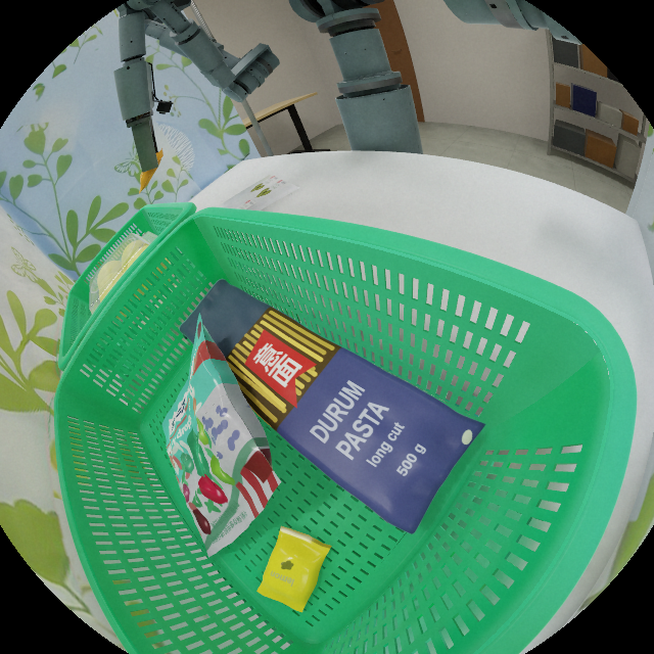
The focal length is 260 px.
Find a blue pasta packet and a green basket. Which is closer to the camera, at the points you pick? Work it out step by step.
Blue pasta packet: pixel (320, 395), depth ≈ 15.1 cm
Green basket: pixel (535, 395), depth ≈ 9.3 cm
Compare the depths: 9.3 < 15.1
Closer: green basket
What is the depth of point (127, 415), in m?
0.222
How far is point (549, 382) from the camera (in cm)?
8.4
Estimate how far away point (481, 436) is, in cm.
13.9
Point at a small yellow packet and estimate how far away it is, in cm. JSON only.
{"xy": [293, 580], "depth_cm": 11.0}
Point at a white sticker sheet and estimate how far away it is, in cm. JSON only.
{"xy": [261, 189], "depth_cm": 47.7}
